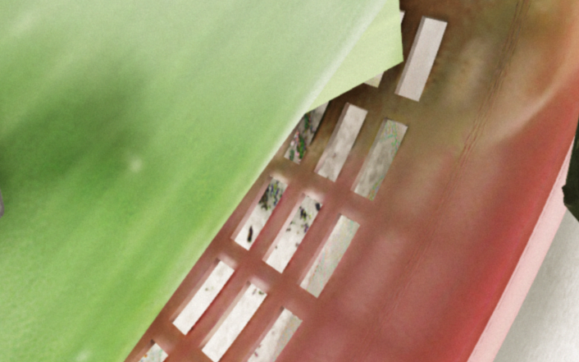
[INFO] estimated 3D distance, pixel (462, 197) to pixel (204, 63): 81 millimeters
[INFO] estimated 3D distance, pixel (472, 272) to pixel (175, 186): 82 millimeters
[INFO] estimated 3D distance, pixel (157, 71) to pixel (430, 260): 90 millimeters
[INFO] camera-nearest of pixel (462, 197) and pixel (204, 63): pixel (204, 63)
